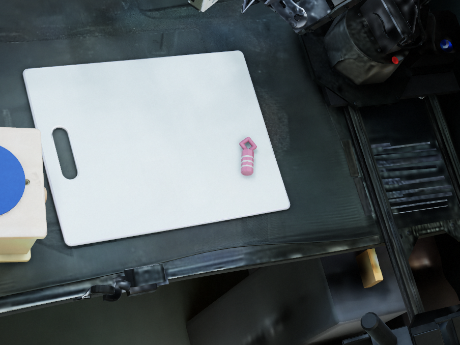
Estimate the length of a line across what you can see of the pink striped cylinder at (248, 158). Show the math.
True span ≈ 6.3 cm
Endpoints: (247, 136), (249, 175)
Apparent span = √((249 - 247)² + (175 - 136)²) = 39 px
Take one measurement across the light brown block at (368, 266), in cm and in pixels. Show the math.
True span ≈ 5.7 cm
Endpoints: (364, 251), (374, 284)
Apparent span = √((374 - 364)² + (284 - 251)²) = 34 px
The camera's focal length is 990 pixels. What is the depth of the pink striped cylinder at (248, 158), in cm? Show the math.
Distance = focal length × true span / apparent span = 990 × 6.3 / 39 = 159.9 cm
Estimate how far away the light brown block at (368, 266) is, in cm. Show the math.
Distance = focal length × true span / apparent span = 990 × 5.7 / 34 = 166.0 cm
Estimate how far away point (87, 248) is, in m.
1.386
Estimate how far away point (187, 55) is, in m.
1.573
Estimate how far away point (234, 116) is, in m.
1.562
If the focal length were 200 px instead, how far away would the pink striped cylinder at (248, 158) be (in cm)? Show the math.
Distance = focal length × true span / apparent span = 200 × 6.3 / 39 = 32.3 cm
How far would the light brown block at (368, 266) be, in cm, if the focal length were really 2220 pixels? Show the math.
Distance = focal length × true span / apparent span = 2220 × 5.7 / 34 = 372.2 cm
